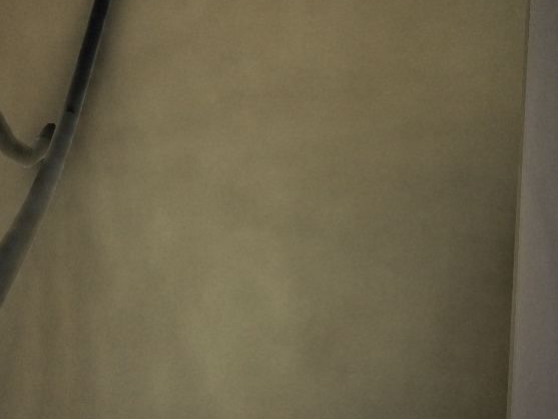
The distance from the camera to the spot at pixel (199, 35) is 57.7 centimetres.
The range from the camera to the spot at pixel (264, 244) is 49.3 centimetres.
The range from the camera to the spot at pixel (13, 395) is 44.3 centimetres.
